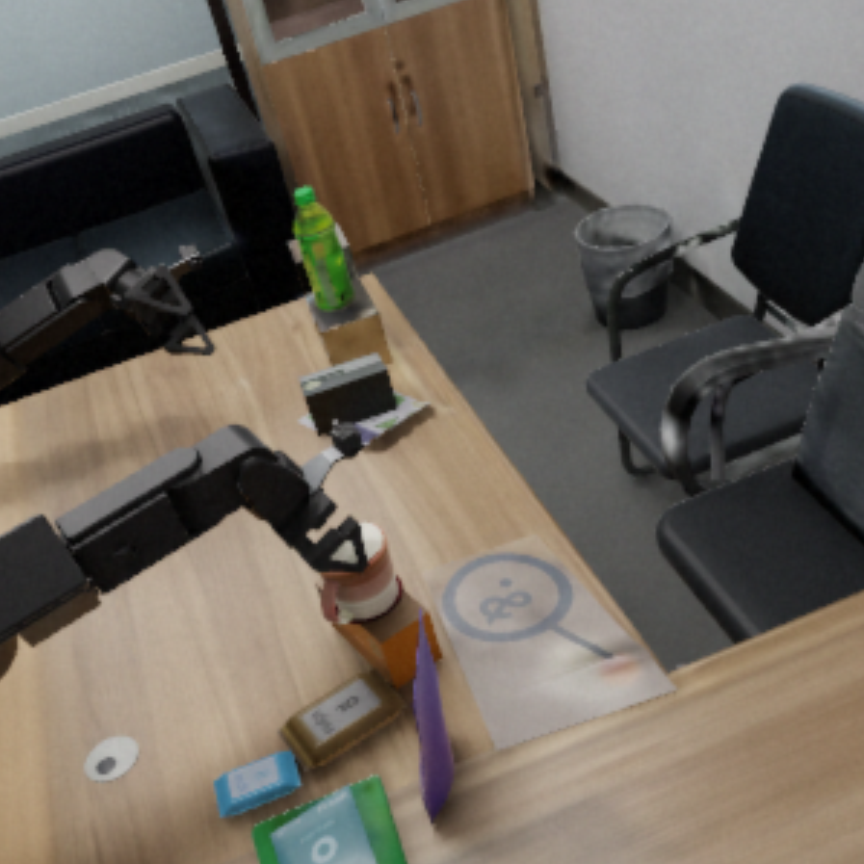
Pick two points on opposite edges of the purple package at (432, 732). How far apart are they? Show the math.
True span ~ 18.2 cm
Edges: (425, 636), (439, 810)
Span in the image = sqrt((439 - 425)**2 + (810 - 636)**2) = 175 px
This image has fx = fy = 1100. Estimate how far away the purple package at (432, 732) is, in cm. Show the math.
Depth = focal length * true span / span in the image = 1100 * 18.2 / 175 = 114.4 cm
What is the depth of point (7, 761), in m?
1.324
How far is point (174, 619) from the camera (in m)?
1.458
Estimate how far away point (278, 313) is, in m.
2.058
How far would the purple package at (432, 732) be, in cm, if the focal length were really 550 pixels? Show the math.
Depth = focal length * true span / span in the image = 550 * 18.2 / 175 = 57.2 cm
